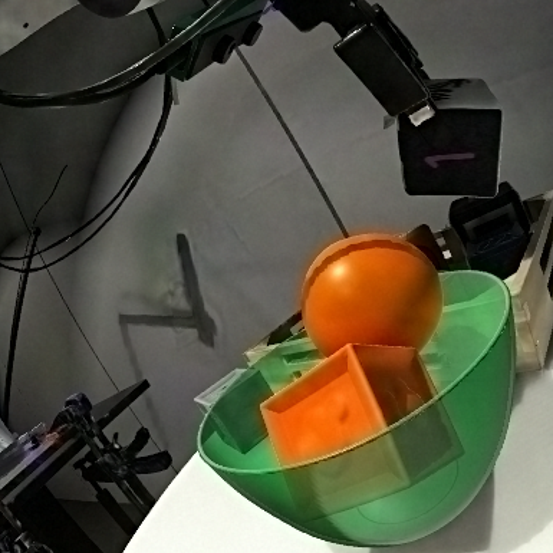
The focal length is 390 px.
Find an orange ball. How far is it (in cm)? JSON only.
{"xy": [361, 275], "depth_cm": 17.0}
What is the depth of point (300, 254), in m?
1.01
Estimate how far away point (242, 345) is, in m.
1.21
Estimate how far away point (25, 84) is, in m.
1.15
